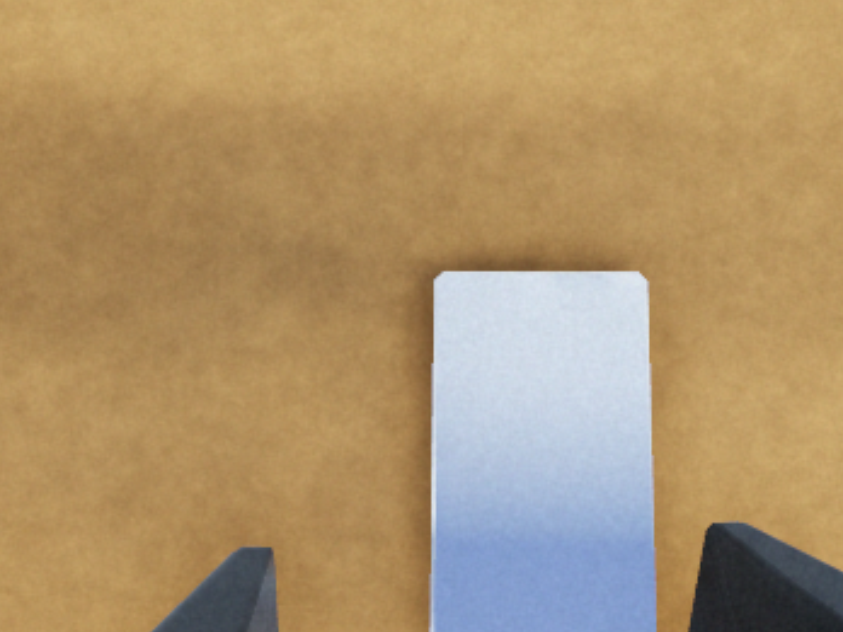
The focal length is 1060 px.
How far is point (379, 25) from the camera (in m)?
0.117
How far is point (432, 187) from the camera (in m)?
0.115
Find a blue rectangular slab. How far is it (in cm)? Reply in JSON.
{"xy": [529, 565], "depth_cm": 10.8}
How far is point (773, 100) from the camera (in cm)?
11.4
